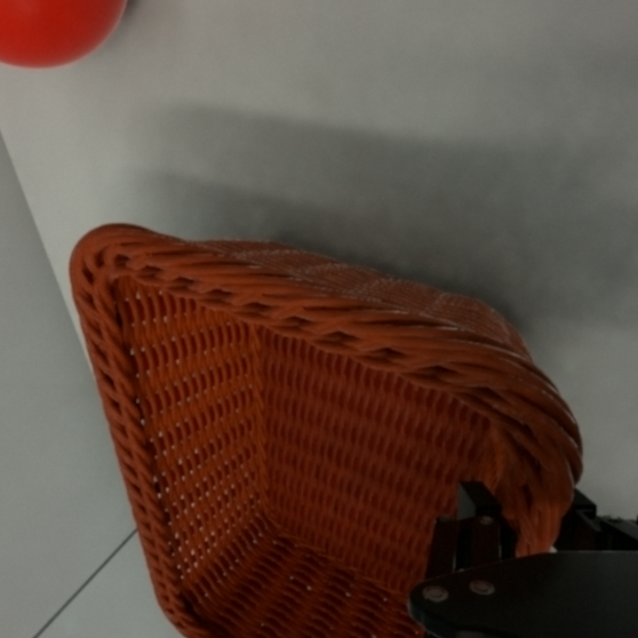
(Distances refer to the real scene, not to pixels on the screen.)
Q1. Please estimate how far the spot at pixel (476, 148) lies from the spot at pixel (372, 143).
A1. Approx. 4.3 cm

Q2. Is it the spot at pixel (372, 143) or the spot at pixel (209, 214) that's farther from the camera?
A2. The spot at pixel (209, 214)

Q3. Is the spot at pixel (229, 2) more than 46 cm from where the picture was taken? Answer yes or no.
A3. No

